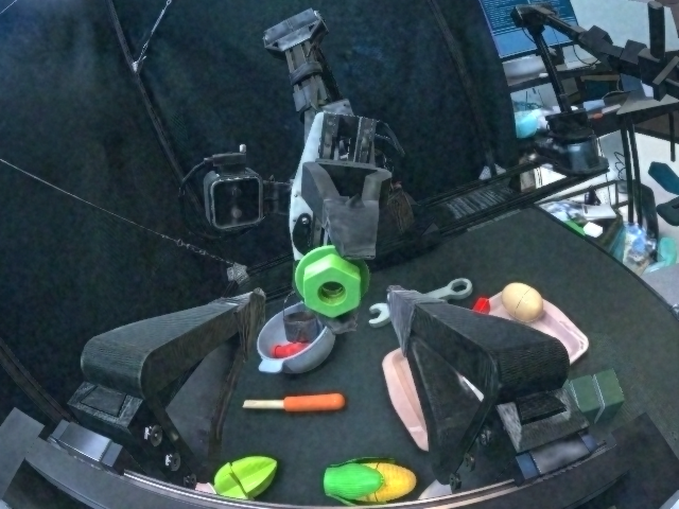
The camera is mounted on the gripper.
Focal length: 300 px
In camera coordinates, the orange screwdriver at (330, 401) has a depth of 31.5 cm.
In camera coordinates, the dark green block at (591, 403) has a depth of 15.9 cm.
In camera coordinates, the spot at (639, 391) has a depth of 15.6 cm.
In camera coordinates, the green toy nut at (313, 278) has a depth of 12.3 cm.
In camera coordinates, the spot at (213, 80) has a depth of 57.8 cm.
